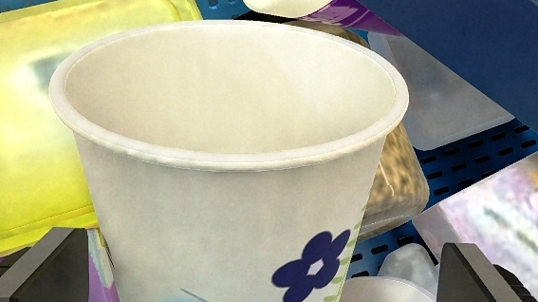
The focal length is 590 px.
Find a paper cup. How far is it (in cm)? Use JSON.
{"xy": [202, 196], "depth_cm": 10.6}
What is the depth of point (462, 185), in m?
0.27
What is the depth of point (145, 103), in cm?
15.9
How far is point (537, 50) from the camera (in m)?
0.17
